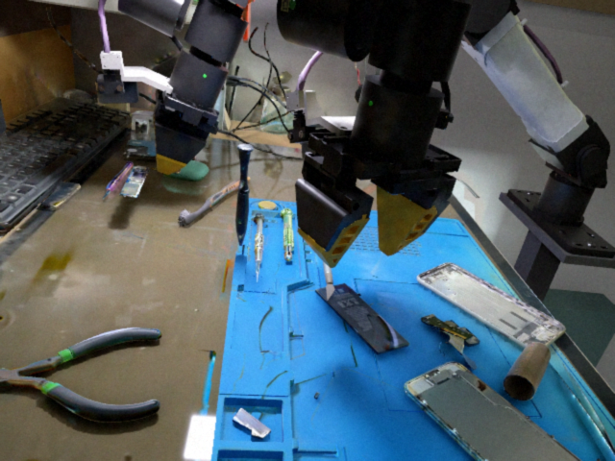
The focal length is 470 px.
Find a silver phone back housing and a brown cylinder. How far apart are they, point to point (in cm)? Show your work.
Silver phone back housing: pixel (458, 282), depth ≈ 50.7 cm
Brown cylinder: pixel (519, 381), depth ≈ 38.0 cm
Difference across the image ≈ 6.6 cm
Depth difference = 50.7 − 38.0 = 12.7 cm
Straight-line distance = √(difference across the image² + depth difference²) = √(6.6² + 12.7²) = 14.3 cm
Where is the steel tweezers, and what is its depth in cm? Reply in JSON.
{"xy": [587, 414], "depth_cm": 34.9}
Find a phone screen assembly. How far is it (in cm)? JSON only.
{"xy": [476, 415], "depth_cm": 33.9}
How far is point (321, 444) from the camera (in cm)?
30.1
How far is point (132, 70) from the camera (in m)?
0.524
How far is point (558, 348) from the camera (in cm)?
43.6
